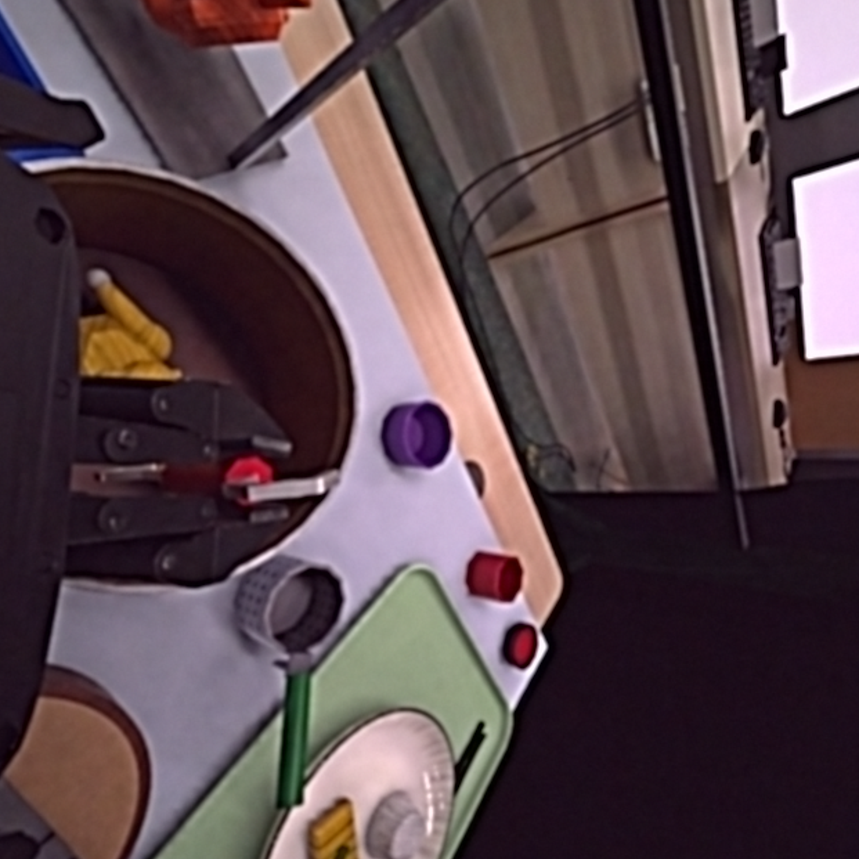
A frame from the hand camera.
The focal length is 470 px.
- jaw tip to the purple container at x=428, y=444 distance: 27 cm.
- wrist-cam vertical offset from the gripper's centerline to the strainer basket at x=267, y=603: 7 cm down.
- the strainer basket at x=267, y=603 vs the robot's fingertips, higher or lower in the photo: Lower.
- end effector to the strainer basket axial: 12 cm.
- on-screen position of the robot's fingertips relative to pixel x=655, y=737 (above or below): Above.
